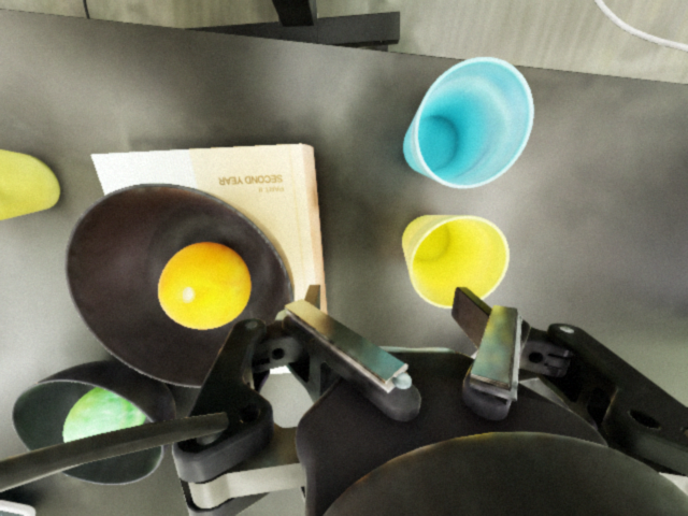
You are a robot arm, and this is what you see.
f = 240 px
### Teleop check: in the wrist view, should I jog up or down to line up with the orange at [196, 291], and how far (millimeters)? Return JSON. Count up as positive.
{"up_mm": -7}

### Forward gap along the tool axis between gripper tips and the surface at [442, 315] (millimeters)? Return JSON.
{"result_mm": 112}

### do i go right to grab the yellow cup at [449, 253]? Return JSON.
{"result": true}

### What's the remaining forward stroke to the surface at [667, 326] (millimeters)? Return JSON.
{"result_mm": 111}

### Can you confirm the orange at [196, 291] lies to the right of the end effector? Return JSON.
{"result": false}

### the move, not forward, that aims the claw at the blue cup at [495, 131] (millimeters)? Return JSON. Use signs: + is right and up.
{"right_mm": 91, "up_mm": 111}

